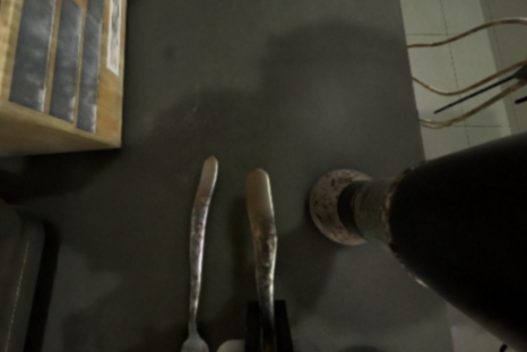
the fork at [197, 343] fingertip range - 7.4 cm
